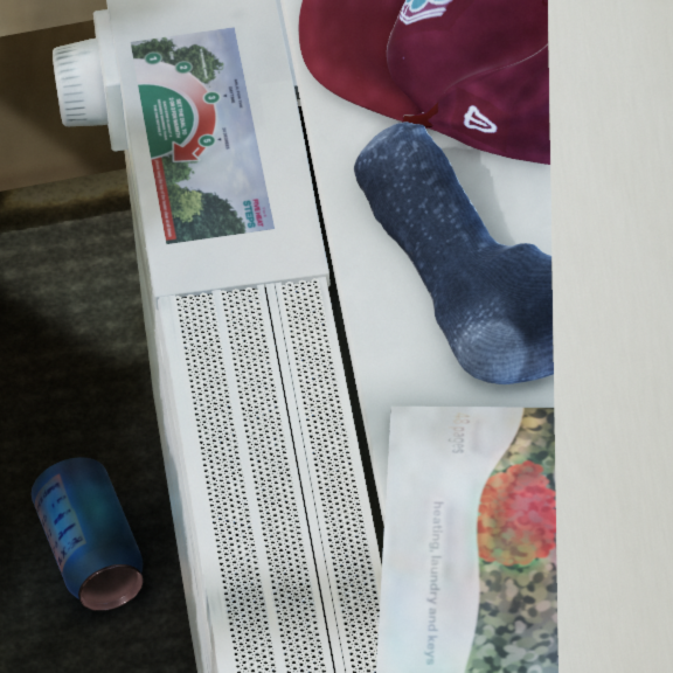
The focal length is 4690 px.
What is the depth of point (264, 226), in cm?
327.8
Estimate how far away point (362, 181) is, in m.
3.056
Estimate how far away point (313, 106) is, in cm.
312.1
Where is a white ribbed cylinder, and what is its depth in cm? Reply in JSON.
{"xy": [70, 61], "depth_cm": 341.4}
